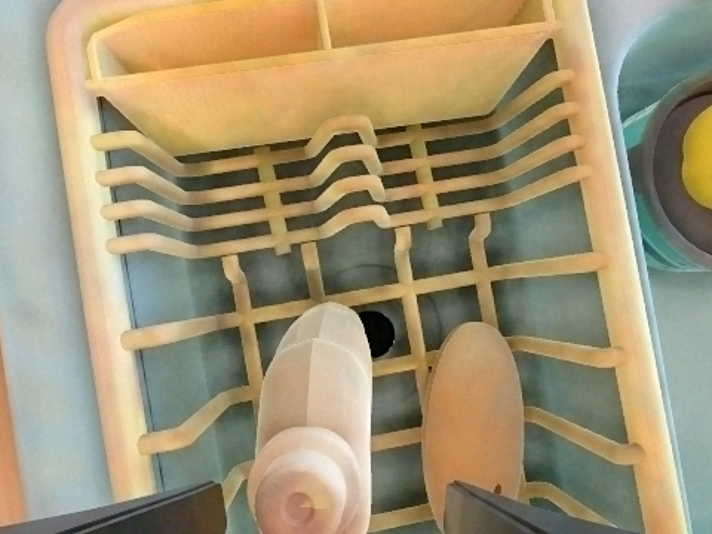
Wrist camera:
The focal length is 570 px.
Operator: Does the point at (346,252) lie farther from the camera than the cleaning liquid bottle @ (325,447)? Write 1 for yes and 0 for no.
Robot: 1
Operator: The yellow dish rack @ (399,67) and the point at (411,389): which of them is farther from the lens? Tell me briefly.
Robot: My answer is the point at (411,389).
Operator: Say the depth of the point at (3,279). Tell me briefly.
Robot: The depth is 136 mm.
